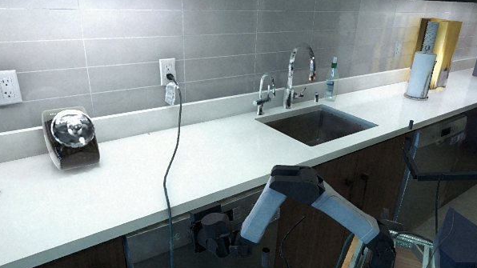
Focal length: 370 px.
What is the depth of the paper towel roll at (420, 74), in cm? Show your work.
Real span ≈ 28.3 cm
Endpoints: (415, 97), (426, 53)
Span in the image = √((426 − 415)² + (97 − 53)²) = 45 px
Depth = focal length × real span / span in the image = 370 × 28.3 / 45 = 232.7 cm
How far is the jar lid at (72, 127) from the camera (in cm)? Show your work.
Real span ≈ 13.1 cm
Endpoints: (69, 147), (76, 110)
Span in the image = √((76 − 69)² + (147 − 110)²) = 38 px
Depth = focal length × real span / span in the image = 370 × 13.1 / 38 = 127.6 cm
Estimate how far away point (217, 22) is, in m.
1.71
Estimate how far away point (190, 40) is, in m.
1.65
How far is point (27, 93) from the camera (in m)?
1.32
